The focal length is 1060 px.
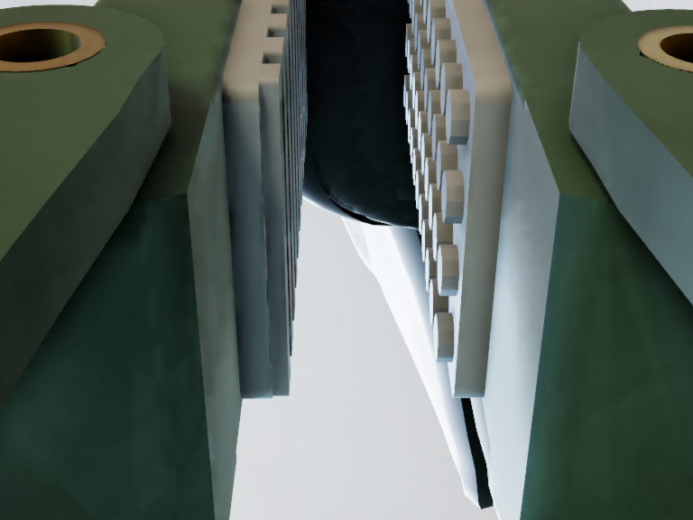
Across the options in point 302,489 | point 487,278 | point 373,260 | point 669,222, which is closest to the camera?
point 669,222

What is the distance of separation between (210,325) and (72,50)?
0.57 inches

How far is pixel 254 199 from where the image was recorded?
6.0 centimetres

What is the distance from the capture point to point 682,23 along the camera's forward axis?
1.90 inches

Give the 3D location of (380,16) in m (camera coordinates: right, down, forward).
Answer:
(0.003, -0.023, 0.100)

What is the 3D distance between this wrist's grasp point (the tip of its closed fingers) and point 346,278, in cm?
19.5

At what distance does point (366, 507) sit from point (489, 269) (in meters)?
0.30

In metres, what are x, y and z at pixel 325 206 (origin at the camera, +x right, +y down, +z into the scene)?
(-0.002, -0.006, 0.115)

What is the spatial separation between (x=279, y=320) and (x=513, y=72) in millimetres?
21

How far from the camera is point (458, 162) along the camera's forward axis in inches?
2.54

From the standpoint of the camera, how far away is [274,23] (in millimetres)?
64

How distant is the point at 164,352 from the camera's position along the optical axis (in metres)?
0.05

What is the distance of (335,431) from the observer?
34.1 cm

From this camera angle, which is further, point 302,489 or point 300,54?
point 302,489

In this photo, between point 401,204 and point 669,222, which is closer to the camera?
point 669,222

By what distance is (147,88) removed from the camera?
1.71 inches

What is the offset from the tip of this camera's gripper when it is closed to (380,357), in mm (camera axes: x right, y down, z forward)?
(9, 63, 196)

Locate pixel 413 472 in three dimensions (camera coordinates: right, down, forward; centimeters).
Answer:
(2.1, 6.5, 32.6)

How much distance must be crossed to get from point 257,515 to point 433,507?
8.9 centimetres

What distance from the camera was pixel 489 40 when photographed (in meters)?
0.06

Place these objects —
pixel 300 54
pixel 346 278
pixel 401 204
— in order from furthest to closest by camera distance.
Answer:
pixel 346 278 → pixel 401 204 → pixel 300 54

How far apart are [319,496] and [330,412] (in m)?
0.04

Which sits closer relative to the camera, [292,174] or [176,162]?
[176,162]

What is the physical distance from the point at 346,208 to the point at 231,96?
5.9 centimetres

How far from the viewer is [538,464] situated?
2.03 inches

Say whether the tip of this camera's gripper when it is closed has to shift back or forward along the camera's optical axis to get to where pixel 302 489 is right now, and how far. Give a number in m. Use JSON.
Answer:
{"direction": "forward", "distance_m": 0.249}
